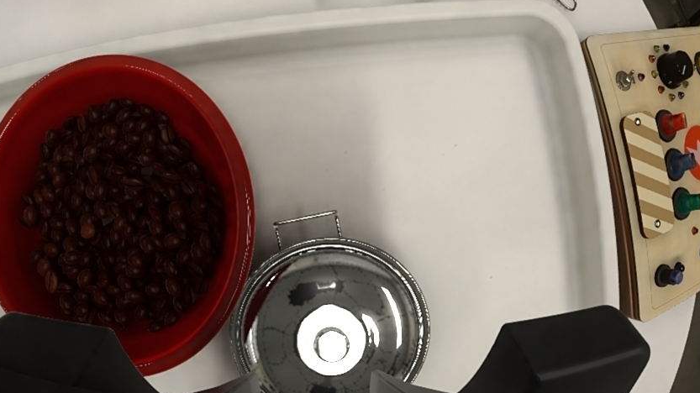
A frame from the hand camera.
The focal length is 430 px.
Left or right: where is point <291, 47> relative to the jaws?
left
Left or right: where is point <141, 339> relative to the jaws?
left
Left or right: where is point <276, 276> relative to the jaws?
left
how far is point <291, 47> in front of gripper along the direction its pointing
0.15 m
I'd like to know the vertical offset, gripper frame, from my fingers' line to point <291, 47>.
0.10 m up
Along the line the hand is pointing, how far ahead of the fingertips does point <276, 276> lie?
0.06 m
